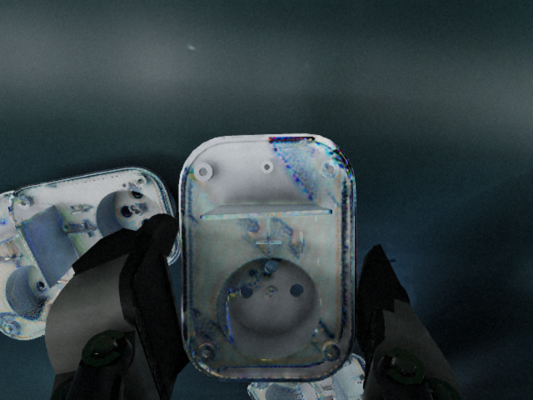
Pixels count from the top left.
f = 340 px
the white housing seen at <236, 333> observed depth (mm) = 120
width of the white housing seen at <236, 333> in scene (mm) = 57
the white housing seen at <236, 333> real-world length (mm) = 81
